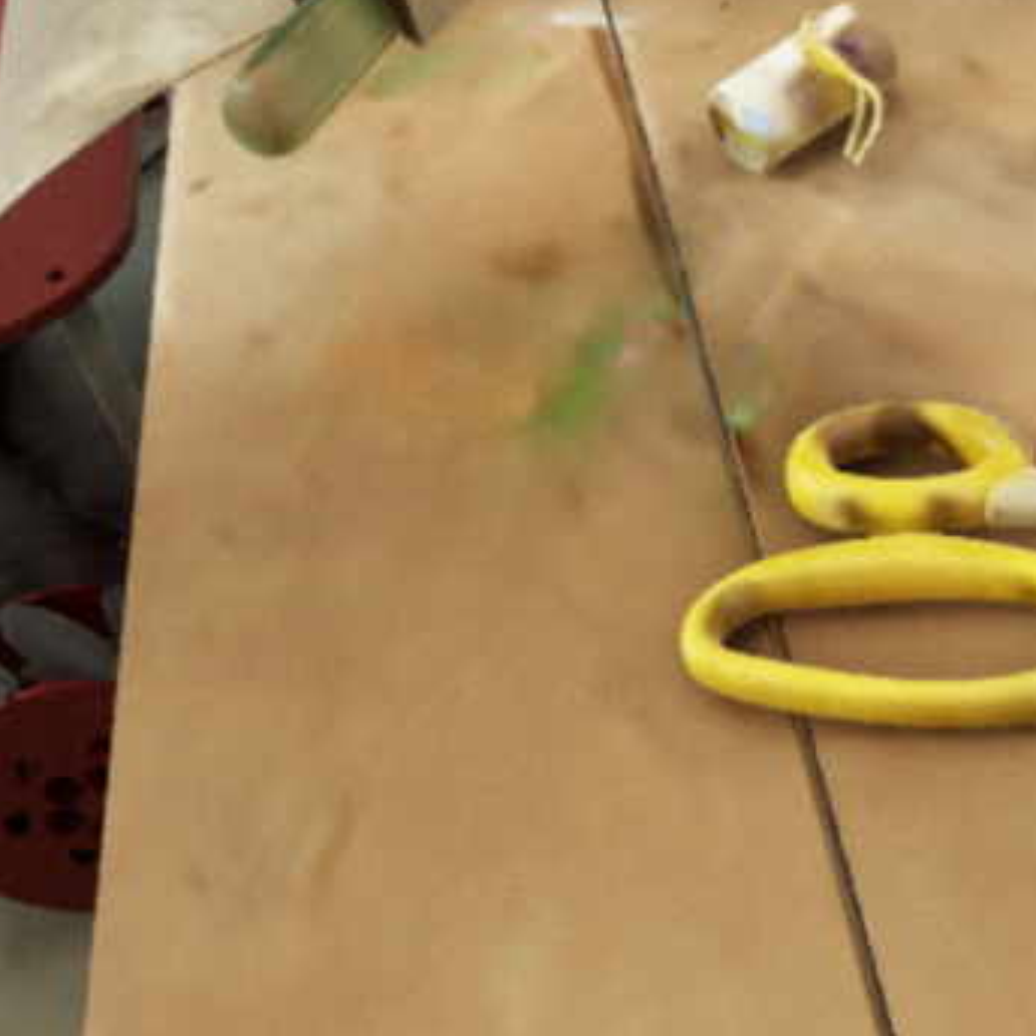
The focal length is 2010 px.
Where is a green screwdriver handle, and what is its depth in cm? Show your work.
Location: (269, 121)
Endpoints: (280, 22), (348, 91)
Size in the image = sqrt((348 - 280)**2 + (91 - 22)**2) = 97 px
Physical size ~ 2.4 cm
Depth = focal length * physical size / size in the image = 2010 * 2.4 / 97 = 49.7 cm
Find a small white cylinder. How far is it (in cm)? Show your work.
Location: (778, 97)
Endpoints: (738, 162), (891, 45)
Size in the image = sqrt((891 - 738)**2 + (162 - 45)**2) = 193 px
Physical size ~ 5.5 cm
Depth = focal length * physical size / size in the image = 2010 * 5.5 / 193 = 57.3 cm
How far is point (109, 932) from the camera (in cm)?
42.6
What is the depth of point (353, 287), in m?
0.59
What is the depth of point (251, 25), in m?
0.75
